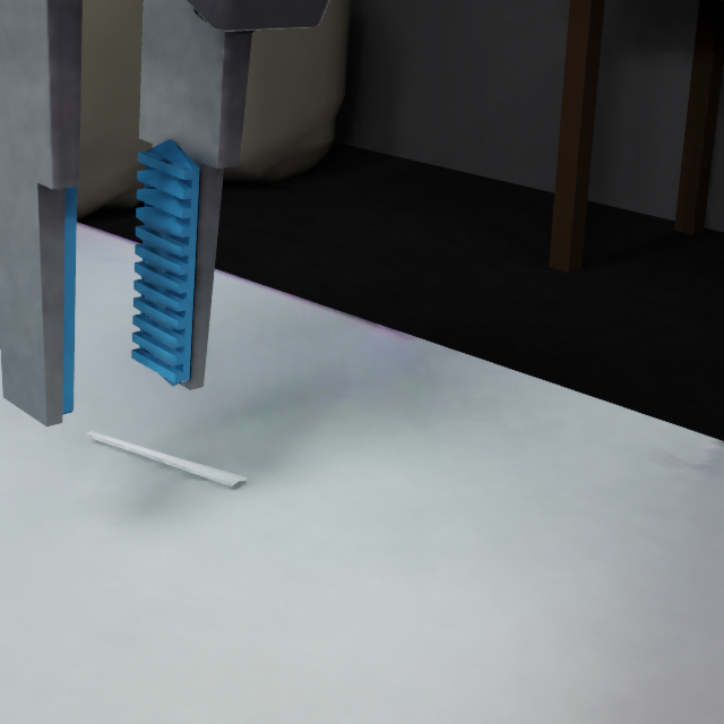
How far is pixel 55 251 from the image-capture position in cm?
26.1

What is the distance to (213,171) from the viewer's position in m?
0.28

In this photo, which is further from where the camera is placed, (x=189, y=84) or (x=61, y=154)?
(x=189, y=84)

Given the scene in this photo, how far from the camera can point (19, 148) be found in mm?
255

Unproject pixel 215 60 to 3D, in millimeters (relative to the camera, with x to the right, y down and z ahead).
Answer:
(-28, -58, 268)

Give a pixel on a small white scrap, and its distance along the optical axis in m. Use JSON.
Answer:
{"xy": [229, 481], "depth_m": 0.338}

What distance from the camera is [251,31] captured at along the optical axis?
0.24 metres

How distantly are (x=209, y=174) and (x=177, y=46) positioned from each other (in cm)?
2.6

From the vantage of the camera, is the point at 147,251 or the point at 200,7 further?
the point at 147,251

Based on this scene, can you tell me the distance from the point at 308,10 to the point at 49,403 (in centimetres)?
9.3

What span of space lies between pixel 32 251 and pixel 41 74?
0.04 m

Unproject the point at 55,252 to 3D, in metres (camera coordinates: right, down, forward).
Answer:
(-0.058, -0.021, 0.261)

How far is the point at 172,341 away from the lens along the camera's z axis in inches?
11.43

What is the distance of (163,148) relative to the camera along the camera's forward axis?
284mm

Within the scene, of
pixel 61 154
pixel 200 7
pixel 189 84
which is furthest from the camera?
pixel 189 84

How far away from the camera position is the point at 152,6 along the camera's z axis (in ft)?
0.92

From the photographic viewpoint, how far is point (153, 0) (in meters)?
0.28
